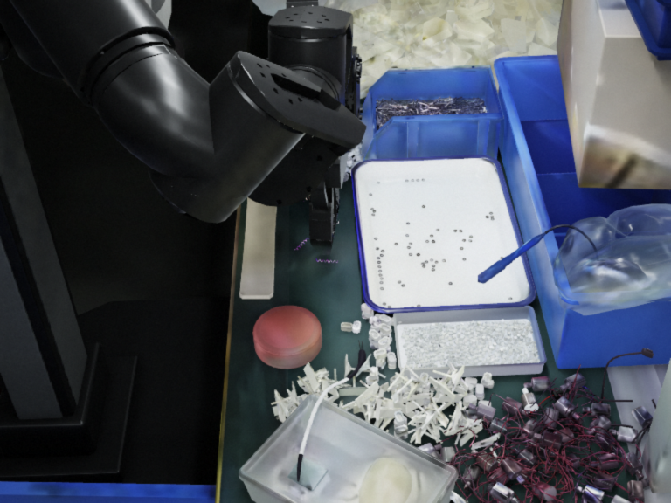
1. How far is it from the white tray at pixel (476, 189) over to the beige strip at pixel (260, 245)?
1.0 ft.
2. I want to know how far the white tray at pixel (476, 189) is from the camera.
4.4 ft.
3. depth of the clear bag at pixel (588, 264)
3.2 ft.
4. Does the gap between the lens and the beige strip at pixel (260, 245) exceed 3 ft? (yes/no)
Yes.
5. please estimate depth for the spot at (32, 491)
3.7 ft.
